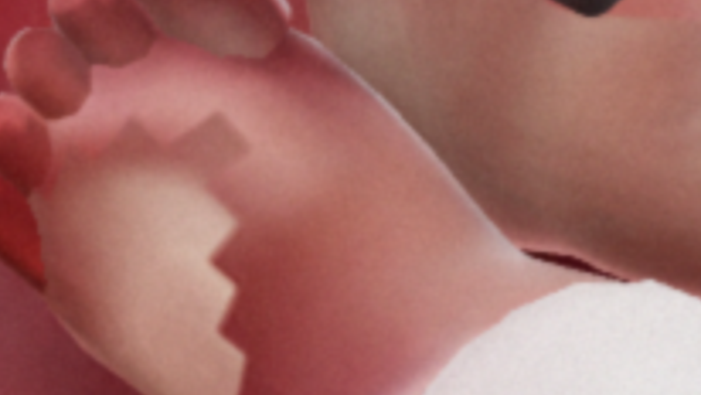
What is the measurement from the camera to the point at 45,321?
50.6 centimetres

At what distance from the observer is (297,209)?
0.452m

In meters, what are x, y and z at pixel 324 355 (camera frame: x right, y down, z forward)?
(-0.002, 0.015, 0.444)

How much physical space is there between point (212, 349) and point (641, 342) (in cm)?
5.0

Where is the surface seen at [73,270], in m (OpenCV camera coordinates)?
(-0.027, 0.007, 0.452)

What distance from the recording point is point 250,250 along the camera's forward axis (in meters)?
0.451

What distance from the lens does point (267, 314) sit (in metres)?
0.450

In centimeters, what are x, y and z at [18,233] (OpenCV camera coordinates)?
(-3.2, 0.3, 45.2)

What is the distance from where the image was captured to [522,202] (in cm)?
48.8

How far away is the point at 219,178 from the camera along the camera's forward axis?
451 millimetres

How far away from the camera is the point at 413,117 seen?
1.615 ft

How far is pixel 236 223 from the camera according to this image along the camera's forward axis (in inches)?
17.75

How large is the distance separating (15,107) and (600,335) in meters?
0.065

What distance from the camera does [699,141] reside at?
0.468 meters
